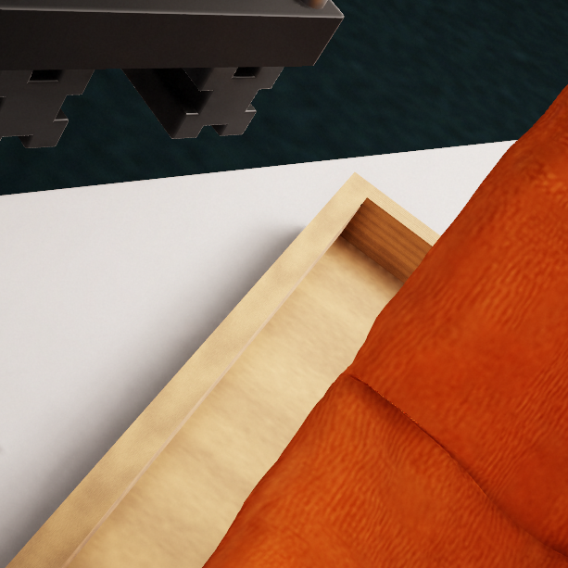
(1) Can you tell how far the wooden tray wall seen at (55, 558) is from the camera in centimeters?
Solution: 24.9 centimetres
(2) Camera distance of the spot at pixel (290, 135) in centimeters?
Solution: 190.4 centimetres
(3) Judging by depth only, is the spot at pixel (301, 182) nearer to the viewer than the spot at pixel (116, 85)? Reply YES or NO.
Solution: YES
